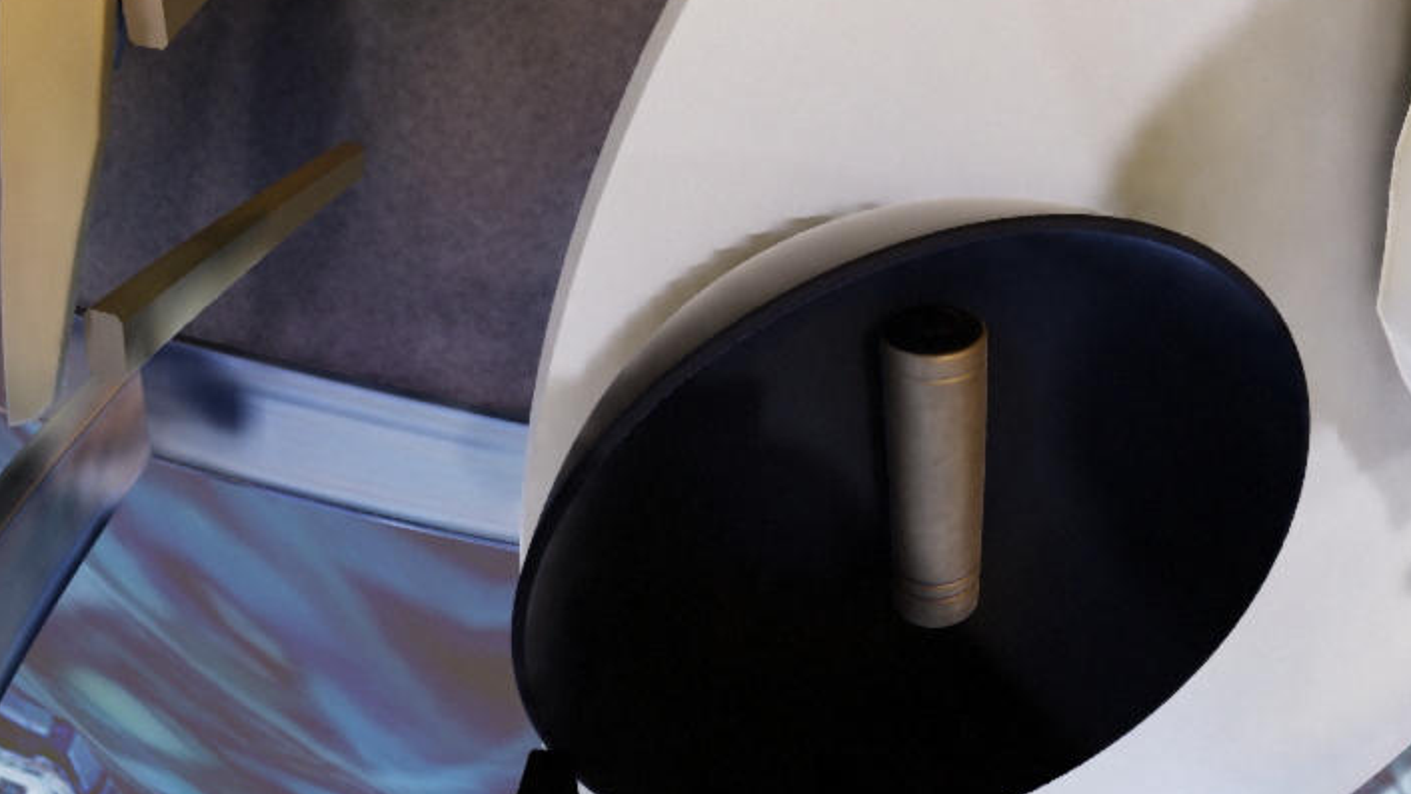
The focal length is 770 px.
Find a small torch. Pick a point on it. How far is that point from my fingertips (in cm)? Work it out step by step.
Where the fingertips would meet: at (691, 785), depth ≈ 11.9 cm
Small torch: at (946, 439), depth ≈ 16.1 cm
Ahead = object depth - fingertip depth = 16.1 - 11.9 = 4.2 cm
Right of the fingertips ≈ 5.4 cm
Down from the fingertips ≈ -5.6 cm
Straight-line distance = sqrt(ahead^2 + right^2 + down^2) = sqrt(4.2^2 + 5.4^2 + (-5.6)^2) = 8.8 cm
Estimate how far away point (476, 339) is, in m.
0.98
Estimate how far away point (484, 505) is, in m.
1.08
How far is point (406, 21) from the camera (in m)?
0.78
